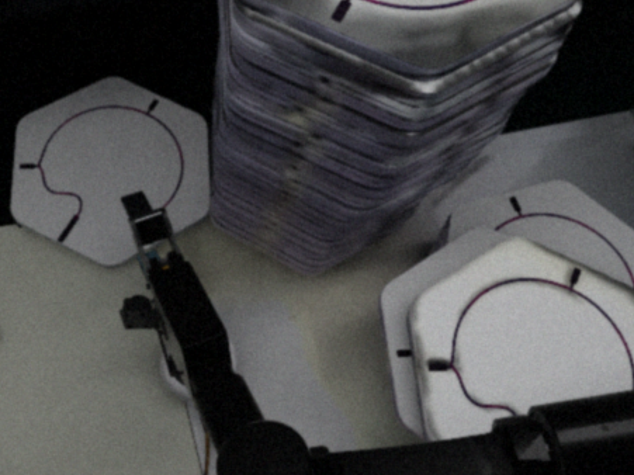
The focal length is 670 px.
Q: How far is the point at 58,472 from me, looking through this camera, in centimeters? Number only.
A: 66.3
Q: How far back from the lens is the point at 234,219, in centimeters? Number only.
A: 77.8
Q: The point at 487,179 is how far from the camera, in centimeters? Number only.
A: 91.7
Q: Quick one: depth of the point at 523,404, in centimeters? Number only.
A: 64.1
